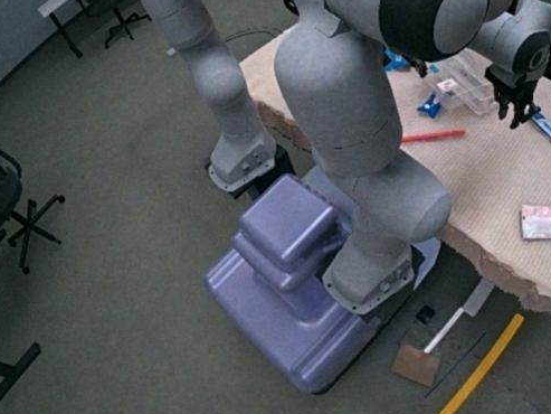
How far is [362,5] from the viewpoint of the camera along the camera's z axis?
229mm

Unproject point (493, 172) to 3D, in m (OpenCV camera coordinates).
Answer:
(0.581, -0.086, 0.832)

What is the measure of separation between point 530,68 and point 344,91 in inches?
16.61

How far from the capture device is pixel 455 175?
0.864m

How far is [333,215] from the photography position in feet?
2.918

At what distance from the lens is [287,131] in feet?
3.938

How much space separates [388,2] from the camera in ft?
0.678

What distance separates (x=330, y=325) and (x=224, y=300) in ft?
1.287

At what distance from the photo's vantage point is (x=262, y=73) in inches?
50.50

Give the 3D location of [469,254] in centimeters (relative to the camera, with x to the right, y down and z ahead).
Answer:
(50.1, 13.0, 83.0)

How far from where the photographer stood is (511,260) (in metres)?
0.711

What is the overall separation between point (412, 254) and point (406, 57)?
1.576 feet

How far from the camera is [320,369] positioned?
1.039m

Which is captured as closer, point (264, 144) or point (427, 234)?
point (427, 234)

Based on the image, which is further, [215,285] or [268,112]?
[215,285]

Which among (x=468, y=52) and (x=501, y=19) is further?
(x=468, y=52)

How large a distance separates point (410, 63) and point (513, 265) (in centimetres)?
55.9

